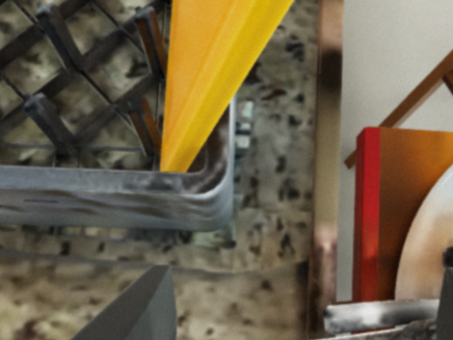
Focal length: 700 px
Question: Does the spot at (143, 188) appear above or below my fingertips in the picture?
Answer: above

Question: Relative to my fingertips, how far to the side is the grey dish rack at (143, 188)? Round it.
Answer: left by 8 cm

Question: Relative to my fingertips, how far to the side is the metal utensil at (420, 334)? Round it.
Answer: right by 7 cm

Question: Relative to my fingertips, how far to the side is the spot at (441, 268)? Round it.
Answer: right by 8 cm

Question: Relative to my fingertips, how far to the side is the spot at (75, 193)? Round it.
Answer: left by 11 cm

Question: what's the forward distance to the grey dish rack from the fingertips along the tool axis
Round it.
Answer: 19 cm

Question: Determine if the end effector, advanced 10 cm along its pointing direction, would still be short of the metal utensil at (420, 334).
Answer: yes

